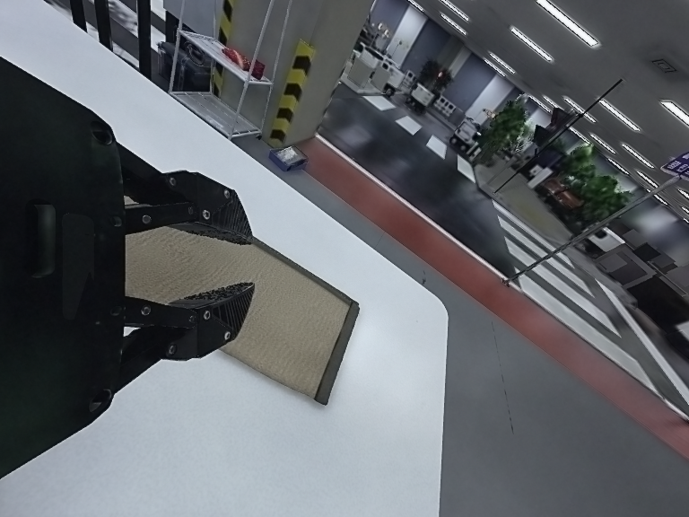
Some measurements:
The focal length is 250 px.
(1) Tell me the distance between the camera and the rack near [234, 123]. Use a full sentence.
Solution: From the look of it, the rack near [234, 123] is 1771 mm from the camera.
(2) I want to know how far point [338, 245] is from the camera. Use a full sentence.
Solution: In this image, the depth of point [338, 245] is roughly 477 mm.
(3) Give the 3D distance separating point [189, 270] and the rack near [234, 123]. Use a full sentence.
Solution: Taking depth into account, point [189, 270] and the rack near [234, 123] are 1872 mm apart.
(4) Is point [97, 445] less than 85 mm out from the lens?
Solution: no
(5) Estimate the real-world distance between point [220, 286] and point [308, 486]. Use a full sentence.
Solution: Point [308, 486] lies at a distance from point [220, 286] of about 227 mm.
